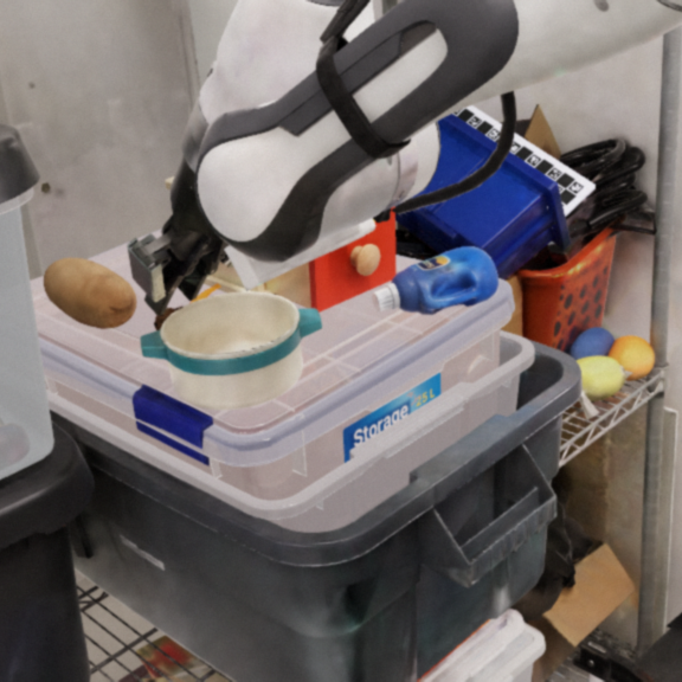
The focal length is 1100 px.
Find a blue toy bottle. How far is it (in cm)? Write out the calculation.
Location: (428, 281)
Edges: (373, 304), (495, 267)
Size in pixels = √((495 - 373)² + (304 - 267)²) = 127 px
Actual size ≈ 12.6 cm
Depth = focal length · actual size / size in pixels = 1100 · 12.6 / 127 = 109.1 cm
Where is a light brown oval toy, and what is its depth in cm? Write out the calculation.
Location: (95, 301)
Edges: (72, 318), (106, 267)
Size in pixels = √((106 - 72)² + (318 - 267)²) = 61 px
Actual size ≈ 6.2 cm
Depth = focal length · actual size / size in pixels = 1100 · 6.2 / 61 = 111.8 cm
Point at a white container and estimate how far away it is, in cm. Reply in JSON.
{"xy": [227, 330], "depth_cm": 104.1}
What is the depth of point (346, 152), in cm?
62.3
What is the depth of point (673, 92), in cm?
144.8
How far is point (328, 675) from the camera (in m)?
1.00
